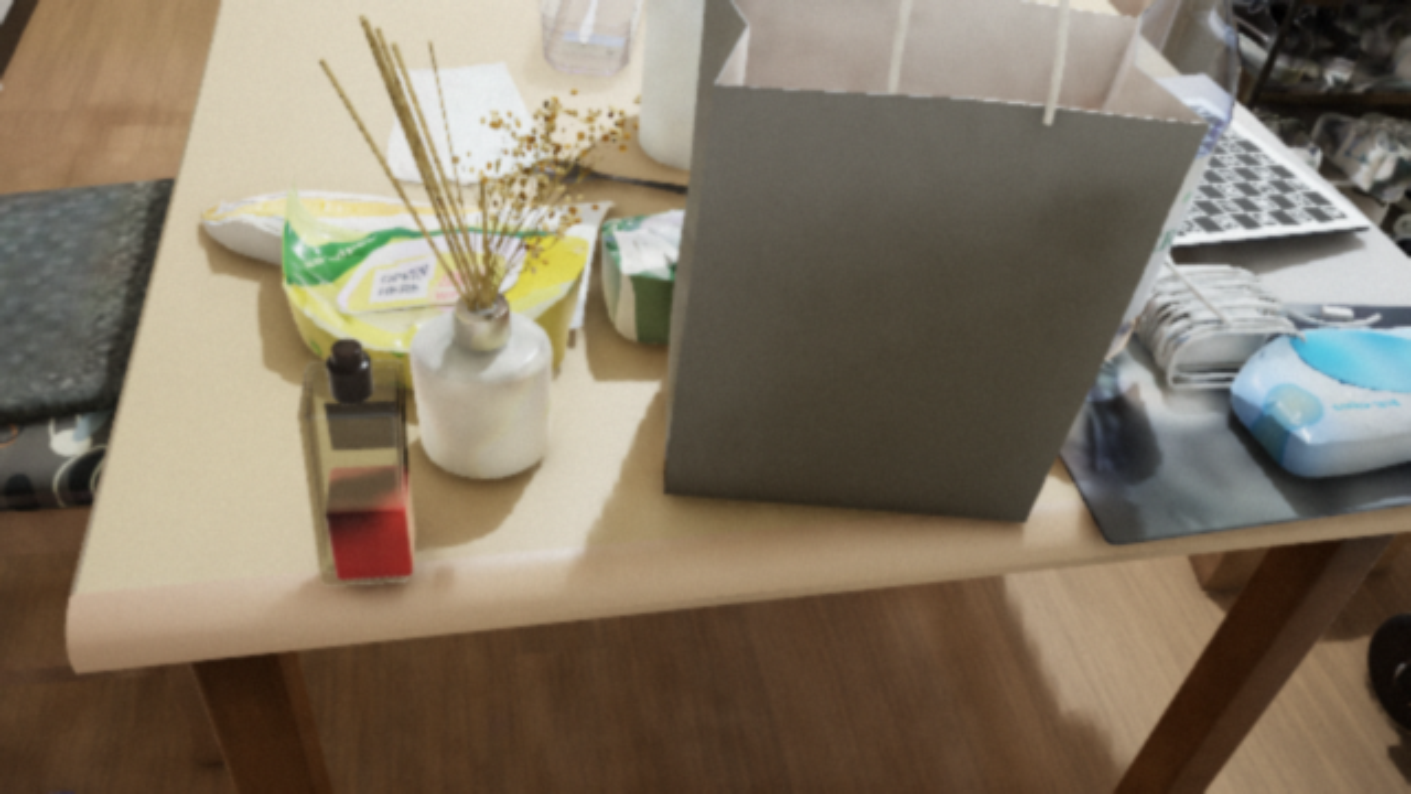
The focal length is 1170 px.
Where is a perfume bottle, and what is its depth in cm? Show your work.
Location: (360, 539)
Endpoints: (304, 464), (407, 457)
Size in the image = sqrt((407 - 304)^2 + (464 - 457)^2) = 103 px
Real size: about 4.6 cm
Depth = focal length * real size / size in the image = 1170 * 4.6 / 103 = 52.3 cm
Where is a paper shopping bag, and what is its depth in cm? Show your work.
Location: (907, 301)
Endpoints: (681, 233), (1144, 269)
Size in the image = sqrt((1144 - 681)^2 + (269 - 233)^2) = 464 px
Real size: about 23.9 cm
Depth = focal length * real size / size in the image = 1170 * 23.9 / 464 = 60.3 cm
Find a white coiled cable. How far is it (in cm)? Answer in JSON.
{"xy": [1215, 325], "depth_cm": 75.7}
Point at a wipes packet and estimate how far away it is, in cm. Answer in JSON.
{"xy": [1306, 428], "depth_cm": 69.7}
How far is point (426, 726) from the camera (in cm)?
139.0
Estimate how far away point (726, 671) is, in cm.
148.6
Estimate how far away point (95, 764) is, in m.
1.318
